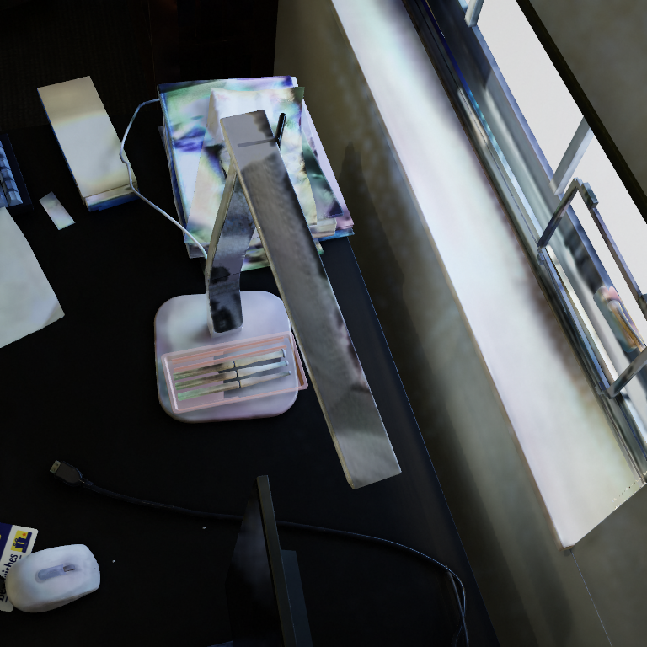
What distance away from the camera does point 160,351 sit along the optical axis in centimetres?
108.0

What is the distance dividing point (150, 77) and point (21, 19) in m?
0.502

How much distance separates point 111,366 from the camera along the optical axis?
1072mm

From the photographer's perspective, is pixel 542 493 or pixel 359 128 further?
pixel 359 128

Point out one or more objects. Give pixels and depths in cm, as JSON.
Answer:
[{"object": "white computer mouse", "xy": [45, 569], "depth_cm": 89.8}, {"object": "black monitor", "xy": [279, 596], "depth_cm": 55.2}, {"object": "desk lamp", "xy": [251, 180], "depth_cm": 74.3}, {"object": "paper slip", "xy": [56, 211], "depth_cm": 118.7}, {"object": "folder", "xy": [190, 127], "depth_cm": 122.3}, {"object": "translucent pink tray", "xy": [176, 361], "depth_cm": 106.8}]

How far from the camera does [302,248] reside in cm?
73.0

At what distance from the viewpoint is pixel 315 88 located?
1672 mm

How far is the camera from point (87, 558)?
0.926 m

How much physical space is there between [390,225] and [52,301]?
559 mm

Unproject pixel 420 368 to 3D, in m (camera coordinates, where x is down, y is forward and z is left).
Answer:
(0.074, 1.364, -0.159)

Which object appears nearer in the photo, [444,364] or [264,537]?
[264,537]

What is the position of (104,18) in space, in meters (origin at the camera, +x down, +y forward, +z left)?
(-0.895, 2.455, 0.642)

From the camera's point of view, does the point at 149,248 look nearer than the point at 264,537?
No

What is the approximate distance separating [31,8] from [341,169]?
1383 mm

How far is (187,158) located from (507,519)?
67.3 cm

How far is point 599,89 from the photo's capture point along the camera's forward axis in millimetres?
840

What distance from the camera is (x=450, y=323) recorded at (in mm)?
1206

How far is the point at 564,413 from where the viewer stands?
104.9 cm
